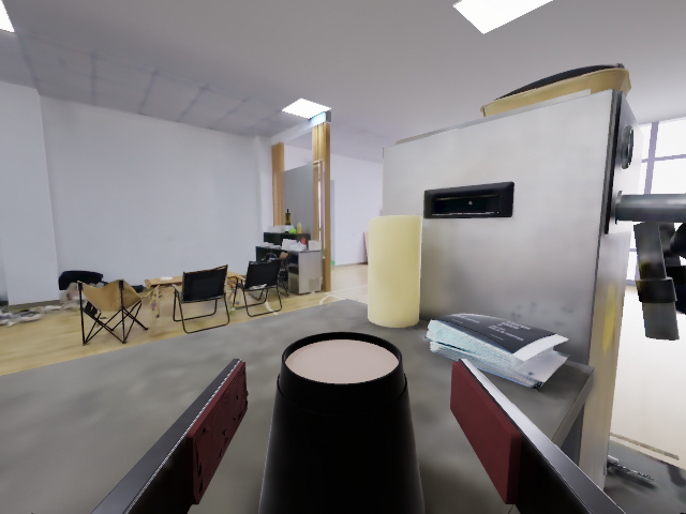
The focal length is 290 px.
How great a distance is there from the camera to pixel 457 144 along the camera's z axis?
0.38m

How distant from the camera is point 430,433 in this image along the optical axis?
19.1 centimetres

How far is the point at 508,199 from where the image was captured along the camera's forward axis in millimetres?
339

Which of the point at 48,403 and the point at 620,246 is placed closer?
the point at 48,403

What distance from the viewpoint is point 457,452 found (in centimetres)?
17.5

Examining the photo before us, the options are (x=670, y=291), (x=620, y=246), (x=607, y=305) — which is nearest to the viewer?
(x=670, y=291)

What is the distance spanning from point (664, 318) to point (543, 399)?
0.19m

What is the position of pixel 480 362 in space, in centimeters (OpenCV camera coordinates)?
(12.7, 9.8, 27.1)

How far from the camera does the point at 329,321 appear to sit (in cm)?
41.1

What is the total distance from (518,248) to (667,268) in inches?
8.59

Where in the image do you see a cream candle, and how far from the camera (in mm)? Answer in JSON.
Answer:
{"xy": [393, 286], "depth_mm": 379}

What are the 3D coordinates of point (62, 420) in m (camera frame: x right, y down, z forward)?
(-0.194, 0.113, 0.203)

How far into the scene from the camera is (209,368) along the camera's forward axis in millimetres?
276

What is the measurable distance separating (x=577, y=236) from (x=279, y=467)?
33.5cm

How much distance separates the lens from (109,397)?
0.23 m

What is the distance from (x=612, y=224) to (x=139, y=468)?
41.3cm

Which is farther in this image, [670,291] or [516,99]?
[516,99]

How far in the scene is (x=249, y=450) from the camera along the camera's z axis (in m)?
0.18
